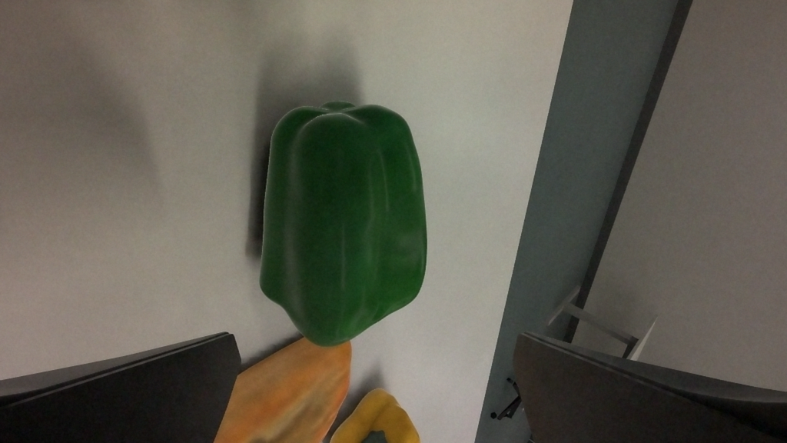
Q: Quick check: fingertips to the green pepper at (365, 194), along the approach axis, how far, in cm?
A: 5.8 cm.
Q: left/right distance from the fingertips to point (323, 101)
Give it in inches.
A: Left: 1.1 in.
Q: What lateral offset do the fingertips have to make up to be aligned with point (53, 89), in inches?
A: Left: 3.6 in.
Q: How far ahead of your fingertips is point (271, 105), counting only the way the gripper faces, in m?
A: 0.100 m.
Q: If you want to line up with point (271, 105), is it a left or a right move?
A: Left.
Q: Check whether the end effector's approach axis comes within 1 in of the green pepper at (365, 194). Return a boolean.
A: True
